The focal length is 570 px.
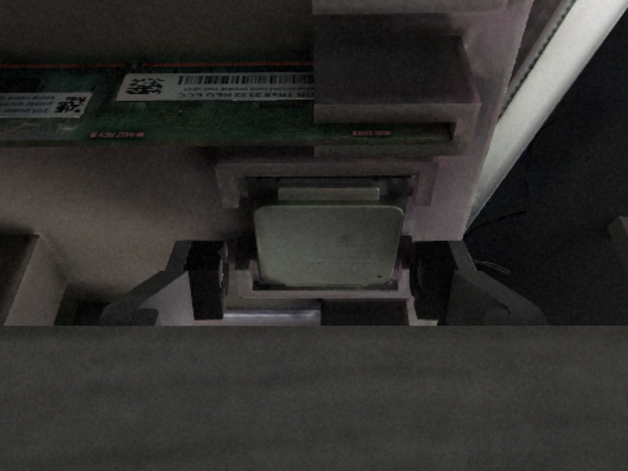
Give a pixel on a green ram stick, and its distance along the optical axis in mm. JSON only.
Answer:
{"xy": [212, 93], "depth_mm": 128}

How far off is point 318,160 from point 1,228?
11.4cm

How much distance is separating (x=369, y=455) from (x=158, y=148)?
103mm

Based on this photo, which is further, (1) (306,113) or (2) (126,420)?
(1) (306,113)

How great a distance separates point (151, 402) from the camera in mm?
107

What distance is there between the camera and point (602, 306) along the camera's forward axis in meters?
1.86

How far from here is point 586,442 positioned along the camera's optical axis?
3.99 inches

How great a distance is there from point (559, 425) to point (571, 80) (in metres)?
0.09

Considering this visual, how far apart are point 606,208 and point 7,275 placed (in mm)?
1550

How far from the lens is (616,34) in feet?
3.52

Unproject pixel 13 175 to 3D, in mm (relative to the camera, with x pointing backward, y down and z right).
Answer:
(-170, -18, -90)

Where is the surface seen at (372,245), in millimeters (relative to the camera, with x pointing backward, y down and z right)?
(-171, 3, 17)

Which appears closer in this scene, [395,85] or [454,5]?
[454,5]

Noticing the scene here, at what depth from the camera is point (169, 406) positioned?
10.7 centimetres

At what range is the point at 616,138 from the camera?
1.28 metres

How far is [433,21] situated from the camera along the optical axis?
130 mm

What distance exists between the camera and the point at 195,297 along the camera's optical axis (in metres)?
0.16
